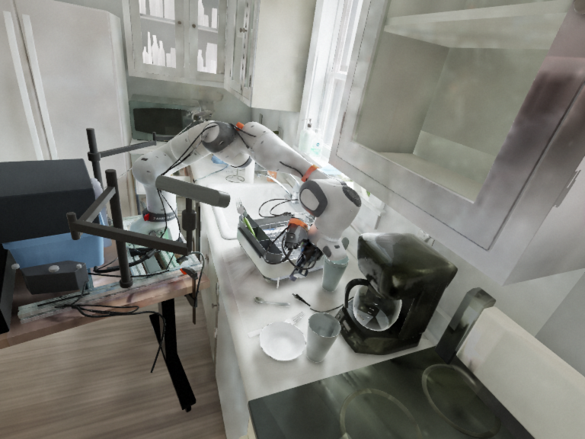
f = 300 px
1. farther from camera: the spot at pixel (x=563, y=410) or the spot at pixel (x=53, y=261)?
spot at pixel (x=53, y=261)
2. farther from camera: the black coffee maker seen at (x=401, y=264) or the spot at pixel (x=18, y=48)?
spot at pixel (x=18, y=48)
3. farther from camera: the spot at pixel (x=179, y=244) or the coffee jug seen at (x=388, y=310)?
coffee jug seen at (x=388, y=310)
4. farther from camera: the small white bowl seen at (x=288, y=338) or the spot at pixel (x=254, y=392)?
small white bowl seen at (x=288, y=338)
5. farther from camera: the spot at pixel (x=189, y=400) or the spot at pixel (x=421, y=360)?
spot at pixel (x=189, y=400)
